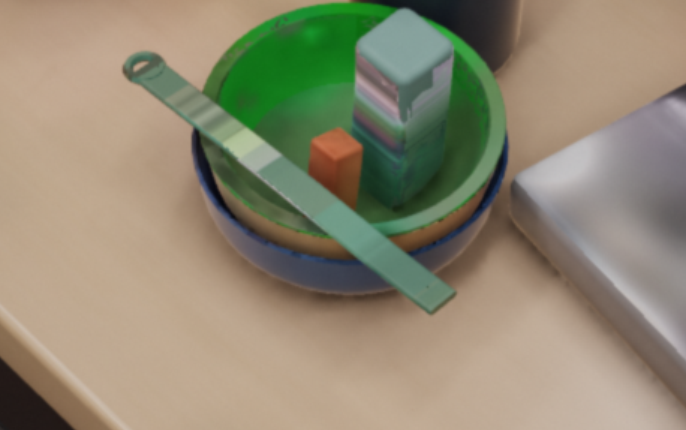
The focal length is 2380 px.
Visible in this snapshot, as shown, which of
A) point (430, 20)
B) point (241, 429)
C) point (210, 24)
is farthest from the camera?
point (210, 24)

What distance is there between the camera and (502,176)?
1.119 metres

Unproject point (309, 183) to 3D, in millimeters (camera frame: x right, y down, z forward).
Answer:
(-15, -14, 1079)

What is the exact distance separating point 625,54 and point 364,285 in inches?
8.58

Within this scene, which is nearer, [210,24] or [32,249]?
[32,249]

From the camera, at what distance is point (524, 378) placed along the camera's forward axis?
109.9 cm

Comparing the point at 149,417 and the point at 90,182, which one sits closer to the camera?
the point at 149,417

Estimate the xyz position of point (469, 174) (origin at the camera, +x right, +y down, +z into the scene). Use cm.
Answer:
(6.0, -1.9, 113.1)

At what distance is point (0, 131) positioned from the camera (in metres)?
1.186

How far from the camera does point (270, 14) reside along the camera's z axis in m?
1.240

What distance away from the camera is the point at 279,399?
1088mm

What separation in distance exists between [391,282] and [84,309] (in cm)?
15.9

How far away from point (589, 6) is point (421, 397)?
267mm

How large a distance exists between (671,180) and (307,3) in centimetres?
23.0

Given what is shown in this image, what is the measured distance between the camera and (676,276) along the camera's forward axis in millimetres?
1093

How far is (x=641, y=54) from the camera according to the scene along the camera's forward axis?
122.8 centimetres

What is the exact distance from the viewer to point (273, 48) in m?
1.152

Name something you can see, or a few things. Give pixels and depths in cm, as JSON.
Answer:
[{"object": "long green strip", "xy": [331, 219], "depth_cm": 106.7}, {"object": "grey-green block", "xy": [397, 146], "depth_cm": 110.1}]
